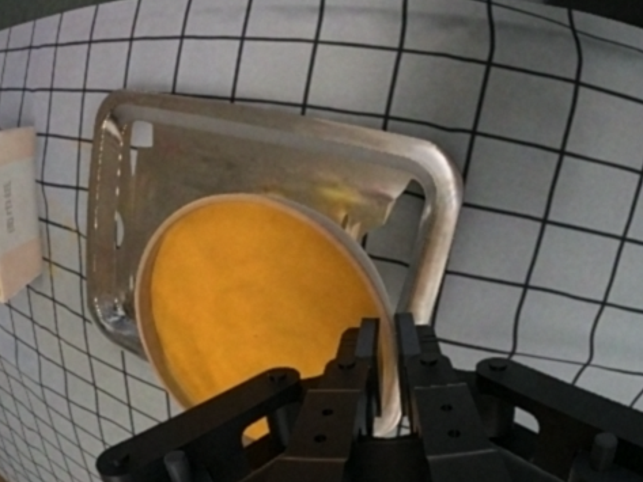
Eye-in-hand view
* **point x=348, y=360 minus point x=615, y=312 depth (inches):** -3.4
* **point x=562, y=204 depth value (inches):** 7.9
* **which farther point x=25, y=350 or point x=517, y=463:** point x=25, y=350
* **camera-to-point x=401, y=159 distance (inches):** 8.3
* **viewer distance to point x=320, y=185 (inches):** 9.5
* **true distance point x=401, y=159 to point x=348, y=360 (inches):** 5.0
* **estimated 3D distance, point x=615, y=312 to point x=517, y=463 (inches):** 7.3
